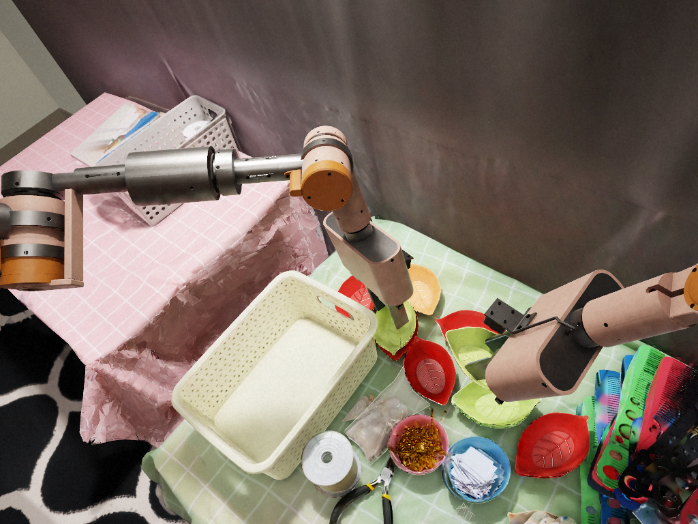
**Compare the depth of the cream plastic basket near (x=235, y=389) and the red leaf bowl near (x=536, y=456). Which is farther?**
the cream plastic basket

**I'm about to grab the cream plastic basket near (x=235, y=389). How wide is it?**
10.9 inches

**Between the red leaf bowl near (x=536, y=456) and the cream plastic basket near (x=235, y=389), what's the distance?**
18.2 inches

